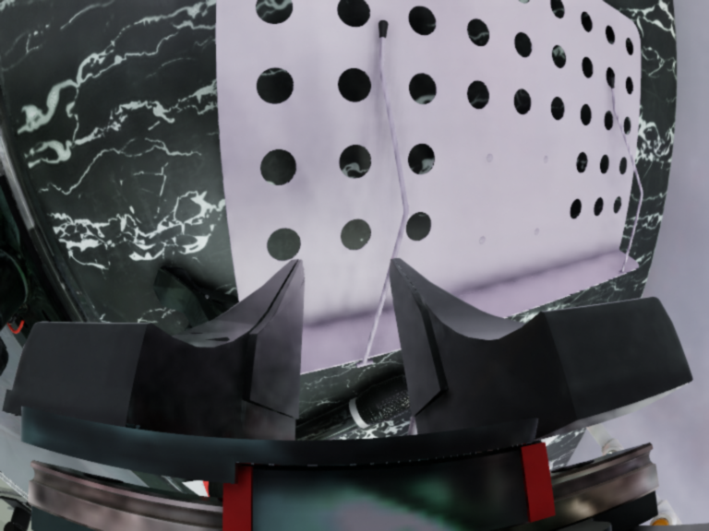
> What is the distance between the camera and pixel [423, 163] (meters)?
About 0.294 m.
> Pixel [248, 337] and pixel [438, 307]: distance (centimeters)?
About 4.8 cm.
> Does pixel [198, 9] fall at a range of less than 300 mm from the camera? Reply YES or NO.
YES.
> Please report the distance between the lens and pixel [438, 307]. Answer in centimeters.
About 9.2 cm.
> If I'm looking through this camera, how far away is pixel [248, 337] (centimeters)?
About 7.4 cm.
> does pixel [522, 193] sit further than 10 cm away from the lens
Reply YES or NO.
YES.
